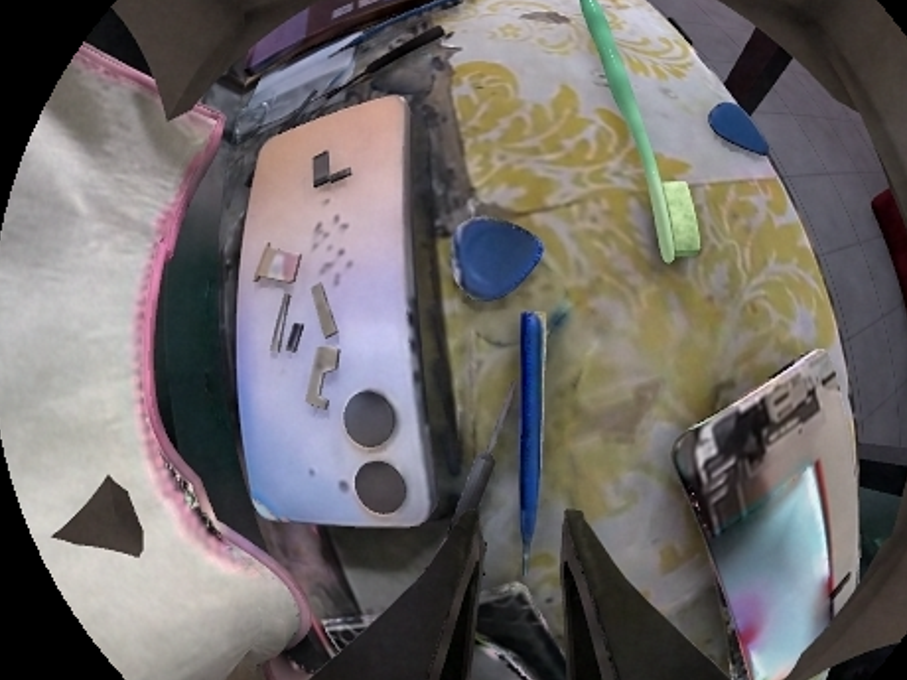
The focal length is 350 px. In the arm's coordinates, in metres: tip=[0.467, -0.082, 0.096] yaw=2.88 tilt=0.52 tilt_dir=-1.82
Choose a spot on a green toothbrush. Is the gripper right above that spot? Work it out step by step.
Green toothbrush: pixel (673, 219)
Going straight down, the gripper lands at: (522, 511)
Offset right in the image ≈ 0.053 m
Offset up in the image ≈ 0.094 m
Image right, in the arm's axes = (cos(yaw), sin(yaw)) = (cos(2.88), sin(2.88)) = (-0.966, 0.259)
Image up, in the arm's axes = (-sin(yaw), cos(yaw)) = (-0.259, -0.966)
Move = offset right × image right + offset up × image up = 0.053 × (-0.966, 0.259) + 0.094 × (-0.259, -0.966) = (-0.076, -0.077) m
Target = tip + move = (0.467, -0.082) + (-0.076, -0.077) = (0.391, -0.159) m
Length of the move = √((-0.076)² + (-0.077)²) = 0.108 m
Lined up (within 0.02 m)? 0.108 ≥ 0.02, so no
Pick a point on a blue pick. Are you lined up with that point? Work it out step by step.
Blue pick: pixel (501, 259)
Going straight down, the gripper lands at: (522, 511)
Offset right in the image ≈ -0.006 m
Offset up in the image ≈ 0.083 m
Image right, in the arm's axes = (cos(yaw), sin(yaw)) = (cos(2.88), sin(2.88)) = (-0.966, 0.259)
Image up, in the arm's axes = (-sin(yaw), cos(yaw)) = (-0.259, -0.966)
Move = offset right × image right + offset up × image up = -0.006 × (-0.966, 0.259) + 0.083 × (-0.259, -0.966) = (-0.016, -0.082) m
Target = tip + move = (0.467, -0.082) + (-0.016, -0.082) = (0.451, -0.164) m
Length of the move = √((-0.016)² + (-0.082)²) = 0.084 m
Lined up (within 0.02 m)? 0.084 ≥ 0.02, so no
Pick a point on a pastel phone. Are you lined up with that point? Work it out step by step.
Pastel phone: pixel (300, 477)
Going straight down, the gripper lands at: (522, 511)
Offset right in the image ≈ -0.073 m
Offset up in the image ≈ 0.007 m
Image right, in the arm's axes = (cos(yaw), sin(yaw)) = (cos(2.88), sin(2.88)) = (-0.966, 0.259)
Image up, in the arm's axes = (-sin(yaw), cos(yaw)) = (-0.259, -0.966)
Move = offset right × image right + offset up × image up = -0.073 × (-0.966, 0.259) + 0.007 × (-0.259, -0.966) = (0.069, -0.026) m
Target = tip + move = (0.467, -0.082) + (0.069, -0.026) = (0.536, -0.108) m
Length of the move = √(0.069² + (-0.026)²) = 0.074 m
Lined up (within 0.02 m)? 0.074 ≥ 0.02, so no
